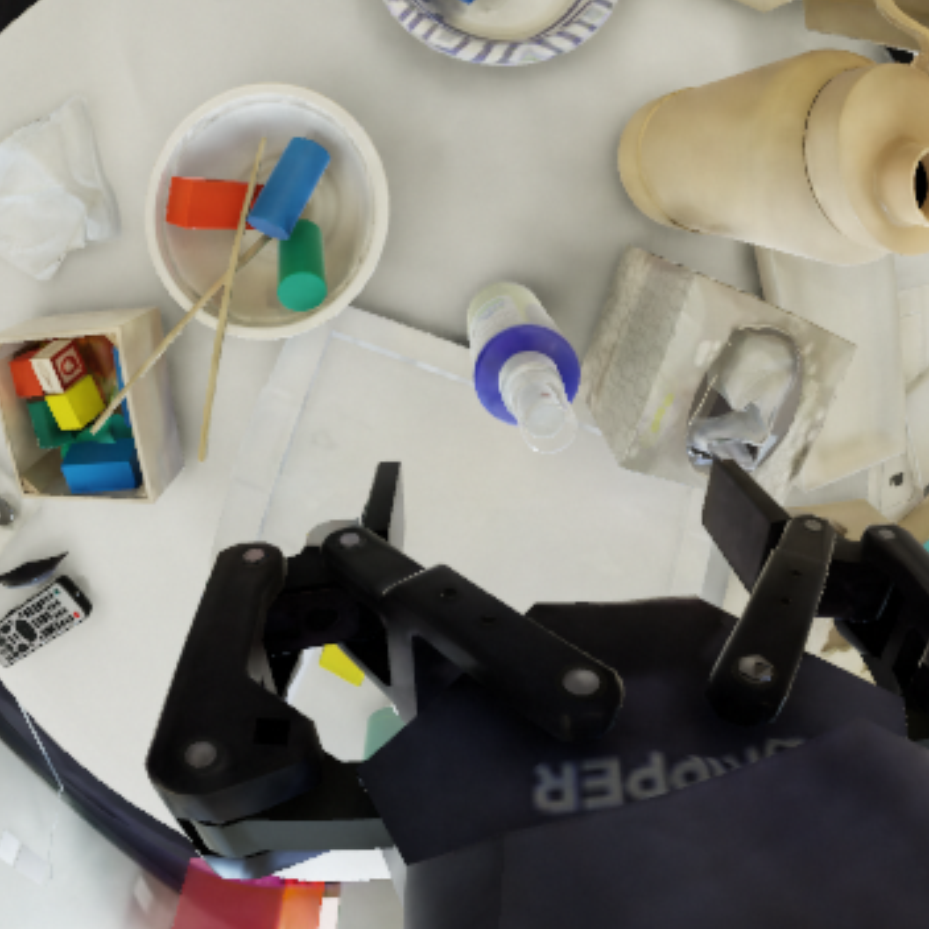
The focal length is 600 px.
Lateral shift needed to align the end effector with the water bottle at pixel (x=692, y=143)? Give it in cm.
Right: 8.2cm

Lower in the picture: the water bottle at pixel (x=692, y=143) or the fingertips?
The fingertips

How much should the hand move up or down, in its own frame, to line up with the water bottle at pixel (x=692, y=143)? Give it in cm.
Up: 10.7cm

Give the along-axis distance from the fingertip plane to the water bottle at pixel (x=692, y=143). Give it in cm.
11.7cm

